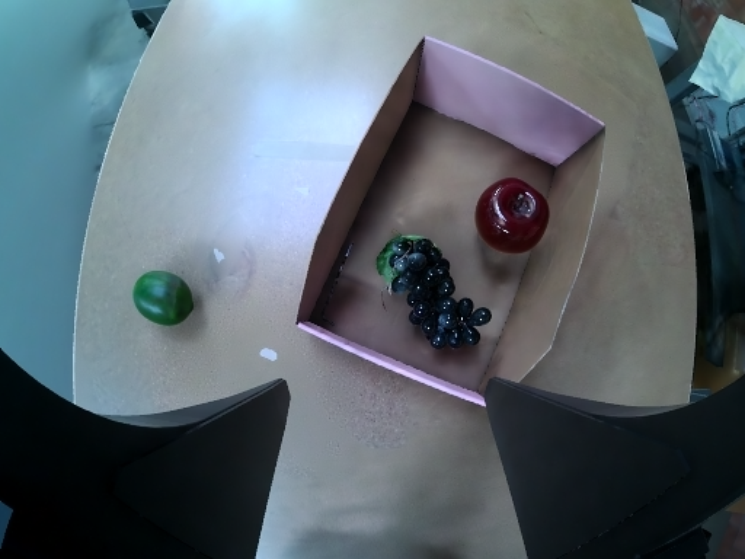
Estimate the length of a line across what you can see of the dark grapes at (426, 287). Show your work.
Real size ≈ 13.9 cm
Edge pixels: (387, 244), (477, 343)
Size in the image = √((477 - 387)² + (343 - 244)²) = 134 px
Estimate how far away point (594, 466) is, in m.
0.057
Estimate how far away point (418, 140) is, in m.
0.402
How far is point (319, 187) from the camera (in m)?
0.398
